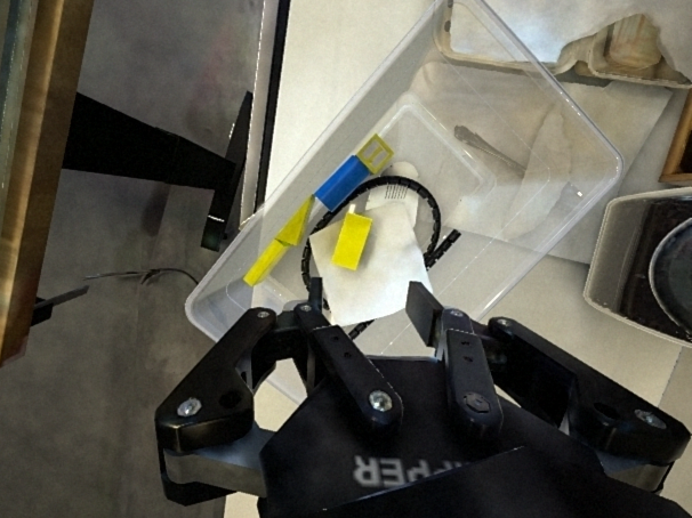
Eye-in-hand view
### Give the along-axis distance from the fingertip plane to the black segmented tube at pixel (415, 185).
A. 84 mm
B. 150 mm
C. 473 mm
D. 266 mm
B. 150 mm

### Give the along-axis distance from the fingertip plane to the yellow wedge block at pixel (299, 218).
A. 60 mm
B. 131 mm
B. 131 mm

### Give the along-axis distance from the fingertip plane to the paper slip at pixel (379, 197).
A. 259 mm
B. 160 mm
B. 160 mm

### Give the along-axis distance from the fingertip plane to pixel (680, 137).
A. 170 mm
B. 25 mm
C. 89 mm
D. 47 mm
A. 170 mm

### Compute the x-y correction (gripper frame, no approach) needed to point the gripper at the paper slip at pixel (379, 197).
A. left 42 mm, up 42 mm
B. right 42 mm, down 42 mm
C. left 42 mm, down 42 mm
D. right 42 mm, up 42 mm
D. right 42 mm, up 42 mm

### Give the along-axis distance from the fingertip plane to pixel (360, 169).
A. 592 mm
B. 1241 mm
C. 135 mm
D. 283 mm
C. 135 mm

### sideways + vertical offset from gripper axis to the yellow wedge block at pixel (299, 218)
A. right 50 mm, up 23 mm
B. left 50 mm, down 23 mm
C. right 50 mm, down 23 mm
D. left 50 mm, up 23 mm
D. left 50 mm, up 23 mm

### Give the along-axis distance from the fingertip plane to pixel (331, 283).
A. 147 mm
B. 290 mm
A. 147 mm

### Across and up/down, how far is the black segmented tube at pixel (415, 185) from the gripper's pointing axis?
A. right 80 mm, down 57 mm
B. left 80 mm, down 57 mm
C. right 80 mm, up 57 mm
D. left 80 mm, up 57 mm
C. right 80 mm, up 57 mm

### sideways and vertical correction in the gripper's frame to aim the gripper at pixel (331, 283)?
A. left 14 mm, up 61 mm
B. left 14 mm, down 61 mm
B. left 14 mm, down 61 mm

